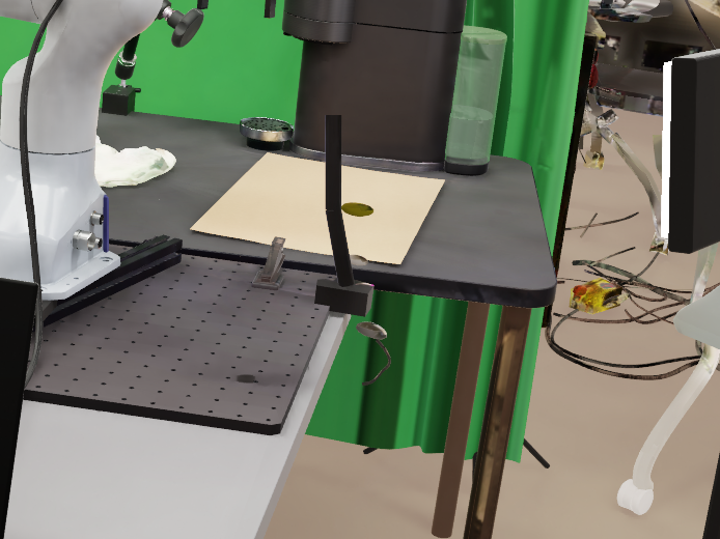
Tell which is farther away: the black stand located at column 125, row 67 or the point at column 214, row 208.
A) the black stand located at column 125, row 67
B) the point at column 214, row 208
A) the black stand located at column 125, row 67
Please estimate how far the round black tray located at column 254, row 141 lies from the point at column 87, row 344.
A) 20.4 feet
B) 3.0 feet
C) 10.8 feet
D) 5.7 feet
B) 3.0 feet
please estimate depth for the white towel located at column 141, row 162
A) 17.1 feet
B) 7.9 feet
B) 7.9 feet
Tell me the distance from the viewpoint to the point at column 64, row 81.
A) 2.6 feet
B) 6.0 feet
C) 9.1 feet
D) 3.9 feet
B) 6.0 feet
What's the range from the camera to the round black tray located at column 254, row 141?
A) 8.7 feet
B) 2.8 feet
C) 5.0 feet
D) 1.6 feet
A) 8.7 feet
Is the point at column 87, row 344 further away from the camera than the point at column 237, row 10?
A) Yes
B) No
B) No
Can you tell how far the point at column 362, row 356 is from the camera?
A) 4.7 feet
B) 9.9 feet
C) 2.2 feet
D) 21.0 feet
B) 9.9 feet
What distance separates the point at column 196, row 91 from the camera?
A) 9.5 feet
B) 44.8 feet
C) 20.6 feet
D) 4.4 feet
A) 9.5 feet
